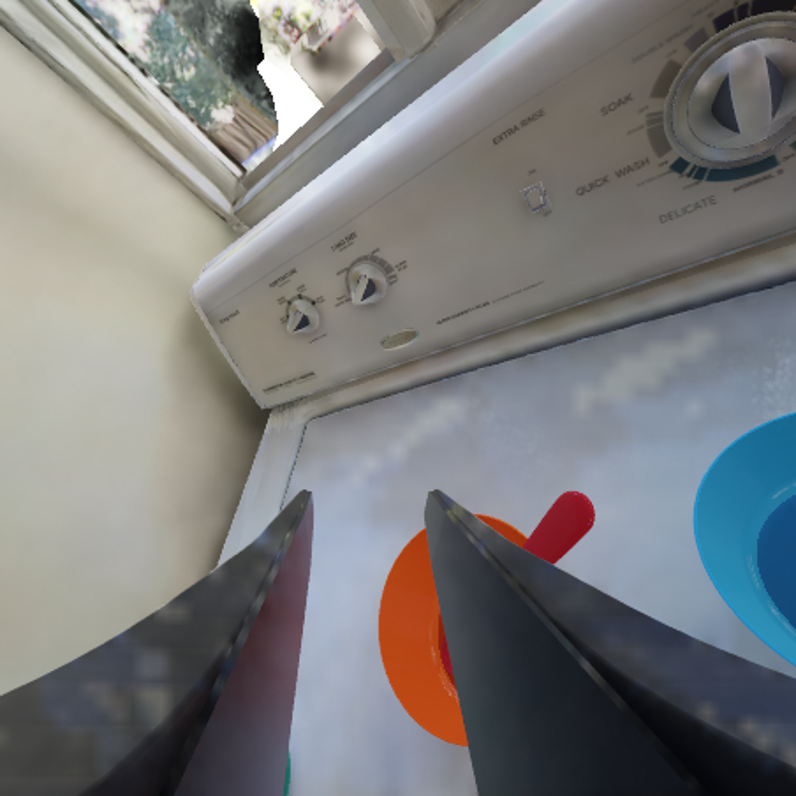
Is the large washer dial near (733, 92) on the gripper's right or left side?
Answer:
Right.
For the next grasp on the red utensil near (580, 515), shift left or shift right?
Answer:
I'm going with right.
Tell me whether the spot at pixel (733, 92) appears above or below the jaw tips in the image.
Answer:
In the image, the spot at pixel (733, 92) is above the jaw tips.
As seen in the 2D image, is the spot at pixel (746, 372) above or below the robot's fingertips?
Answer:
In the 2D image, the spot at pixel (746, 372) is above the robot's fingertips.
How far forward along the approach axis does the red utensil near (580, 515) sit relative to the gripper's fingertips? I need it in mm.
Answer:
Something like 55 mm.
